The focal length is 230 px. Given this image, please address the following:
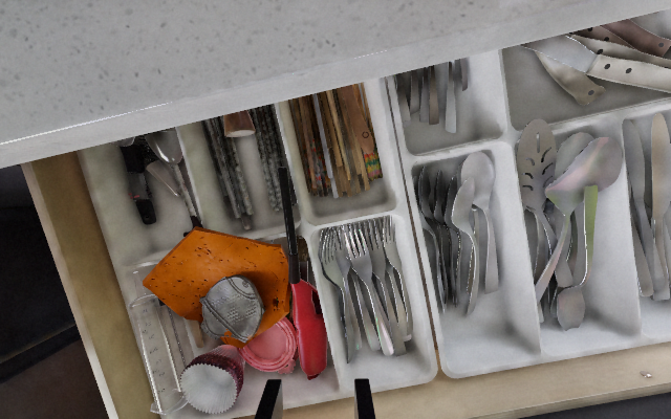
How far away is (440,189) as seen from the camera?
305 mm

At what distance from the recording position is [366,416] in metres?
0.096

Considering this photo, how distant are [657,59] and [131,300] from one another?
0.685m

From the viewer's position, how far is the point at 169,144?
0.284 m

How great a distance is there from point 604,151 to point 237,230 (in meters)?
0.448

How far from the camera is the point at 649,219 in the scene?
30.7 cm

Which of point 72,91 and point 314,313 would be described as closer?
point 72,91

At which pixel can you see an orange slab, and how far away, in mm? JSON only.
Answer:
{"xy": [230, 255], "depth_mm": 268}

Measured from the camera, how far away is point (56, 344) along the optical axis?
1.501ft

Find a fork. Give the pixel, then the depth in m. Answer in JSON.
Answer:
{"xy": [364, 267], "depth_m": 0.297}

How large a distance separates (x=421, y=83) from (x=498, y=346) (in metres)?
0.363

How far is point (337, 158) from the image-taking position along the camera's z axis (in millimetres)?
298

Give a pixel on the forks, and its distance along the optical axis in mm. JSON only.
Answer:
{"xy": [397, 299], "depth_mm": 309}

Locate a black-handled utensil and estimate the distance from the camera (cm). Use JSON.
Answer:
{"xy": [148, 211], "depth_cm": 31.2}

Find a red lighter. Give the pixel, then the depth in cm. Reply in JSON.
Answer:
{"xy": [310, 308], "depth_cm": 29.2}

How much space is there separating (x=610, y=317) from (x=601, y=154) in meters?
0.219

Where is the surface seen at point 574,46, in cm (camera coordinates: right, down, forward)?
(27.7, -18.9, 26.7)

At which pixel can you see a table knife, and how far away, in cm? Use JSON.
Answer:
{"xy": [636, 186], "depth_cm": 29.7}

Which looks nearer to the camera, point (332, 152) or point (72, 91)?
point (72, 91)

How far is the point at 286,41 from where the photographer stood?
146 mm

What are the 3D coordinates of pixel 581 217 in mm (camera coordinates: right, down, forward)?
(329, 11, 308)

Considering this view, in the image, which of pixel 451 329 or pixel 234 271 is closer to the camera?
pixel 234 271

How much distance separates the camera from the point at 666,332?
0.916 feet
